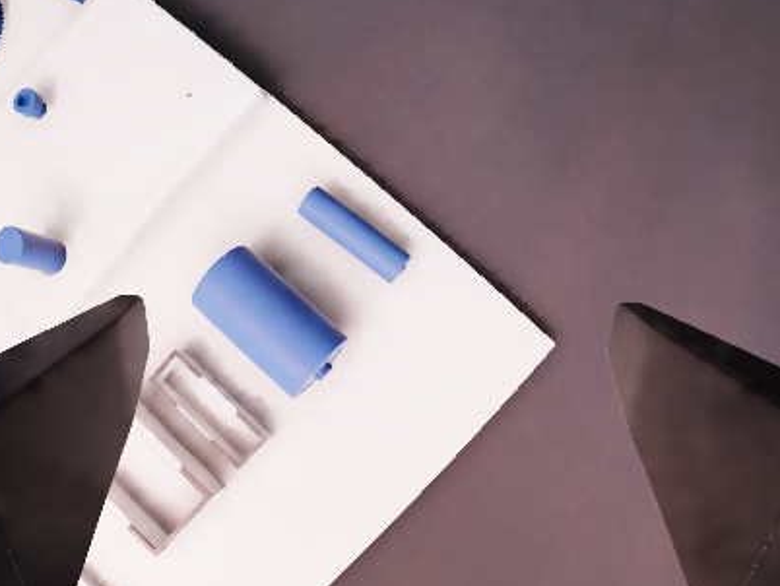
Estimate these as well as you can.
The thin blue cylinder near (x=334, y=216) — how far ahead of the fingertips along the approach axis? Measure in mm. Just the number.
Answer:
166
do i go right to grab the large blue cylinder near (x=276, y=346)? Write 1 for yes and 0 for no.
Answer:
0
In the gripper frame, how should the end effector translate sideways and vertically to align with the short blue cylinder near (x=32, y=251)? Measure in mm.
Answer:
left by 136 and down by 46
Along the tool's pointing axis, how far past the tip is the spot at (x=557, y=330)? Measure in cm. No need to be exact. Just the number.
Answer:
15
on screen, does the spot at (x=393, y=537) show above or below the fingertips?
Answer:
below
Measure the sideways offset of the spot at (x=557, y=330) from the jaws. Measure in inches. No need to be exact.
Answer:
right by 3
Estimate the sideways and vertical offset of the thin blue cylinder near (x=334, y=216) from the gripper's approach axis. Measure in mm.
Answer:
left by 10 and down by 40
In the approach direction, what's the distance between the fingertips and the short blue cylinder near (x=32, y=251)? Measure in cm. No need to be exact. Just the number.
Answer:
15
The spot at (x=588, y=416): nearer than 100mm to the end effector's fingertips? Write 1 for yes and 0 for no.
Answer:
0
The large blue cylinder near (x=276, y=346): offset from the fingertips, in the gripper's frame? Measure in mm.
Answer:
left by 32, down by 78 and forward by 126
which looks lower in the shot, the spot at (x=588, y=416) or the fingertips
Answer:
the spot at (x=588, y=416)
